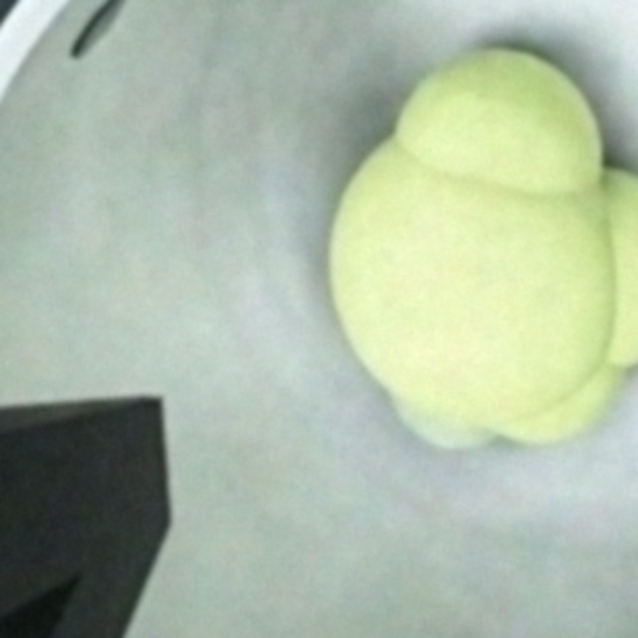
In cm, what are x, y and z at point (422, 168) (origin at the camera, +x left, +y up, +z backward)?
(-1.1, 1.6, -14.3)

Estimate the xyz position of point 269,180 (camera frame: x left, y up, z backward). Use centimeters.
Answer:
(0.6, 1.7, -16.6)

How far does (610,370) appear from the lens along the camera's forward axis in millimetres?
154

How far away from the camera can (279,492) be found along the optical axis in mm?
168

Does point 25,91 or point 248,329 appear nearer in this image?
point 25,91

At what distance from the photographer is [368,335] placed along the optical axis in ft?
0.494

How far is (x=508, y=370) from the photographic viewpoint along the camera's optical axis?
5.77 inches

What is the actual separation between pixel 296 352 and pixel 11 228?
0.193ft

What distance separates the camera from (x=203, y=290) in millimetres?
166

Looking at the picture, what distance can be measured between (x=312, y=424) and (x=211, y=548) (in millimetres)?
26

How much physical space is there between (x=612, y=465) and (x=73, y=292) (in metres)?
0.075

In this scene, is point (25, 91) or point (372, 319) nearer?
point (25, 91)

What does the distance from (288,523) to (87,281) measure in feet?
0.137

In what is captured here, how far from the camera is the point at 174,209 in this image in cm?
16.0

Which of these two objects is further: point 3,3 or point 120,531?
point 3,3

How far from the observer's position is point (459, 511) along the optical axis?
17.8 centimetres

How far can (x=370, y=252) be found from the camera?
0.146 metres
